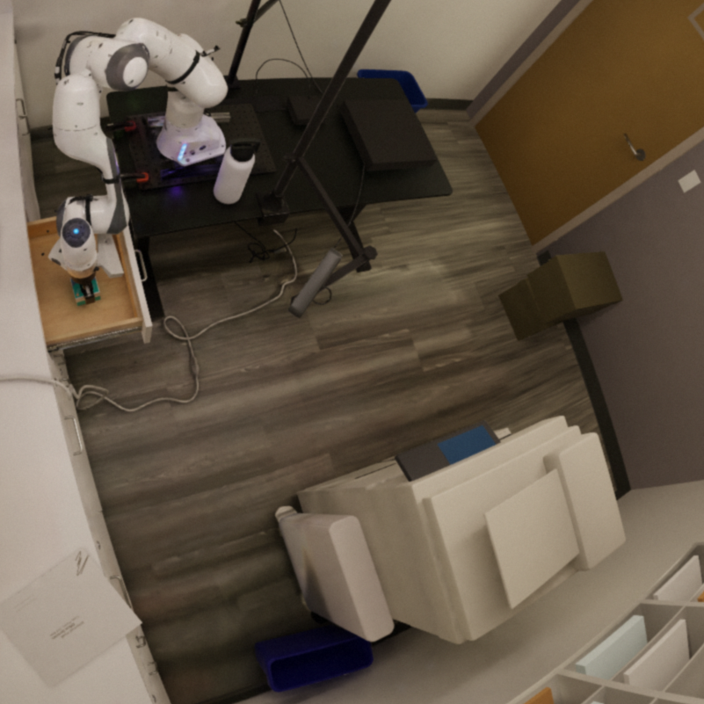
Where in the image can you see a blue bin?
[346, 649]

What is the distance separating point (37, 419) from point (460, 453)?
1.126 meters

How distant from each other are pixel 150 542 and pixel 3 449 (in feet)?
3.286

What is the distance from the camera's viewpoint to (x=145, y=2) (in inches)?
65.40

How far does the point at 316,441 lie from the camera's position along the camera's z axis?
2.326 meters

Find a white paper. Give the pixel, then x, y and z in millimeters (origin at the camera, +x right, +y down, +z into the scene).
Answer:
[62,630], at (-669, 678, 1015)

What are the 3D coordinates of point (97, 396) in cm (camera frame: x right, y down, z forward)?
(-103.3, 18.9, 199.4)

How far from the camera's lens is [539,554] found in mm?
1252

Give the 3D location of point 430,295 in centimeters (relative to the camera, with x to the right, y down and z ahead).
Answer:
(41.6, -29.5, 279.2)

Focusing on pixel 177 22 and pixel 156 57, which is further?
pixel 177 22

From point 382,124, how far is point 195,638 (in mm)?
2153

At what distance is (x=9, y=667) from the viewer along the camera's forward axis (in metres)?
0.931

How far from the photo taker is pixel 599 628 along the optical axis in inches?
59.68

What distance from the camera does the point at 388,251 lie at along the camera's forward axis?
2.764m

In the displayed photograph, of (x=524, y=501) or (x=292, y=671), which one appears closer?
(x=524, y=501)

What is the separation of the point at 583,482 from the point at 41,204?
243.1 cm

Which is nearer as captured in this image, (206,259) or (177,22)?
(177,22)

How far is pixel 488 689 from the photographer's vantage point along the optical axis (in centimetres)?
141.4

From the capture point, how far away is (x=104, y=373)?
2029 millimetres
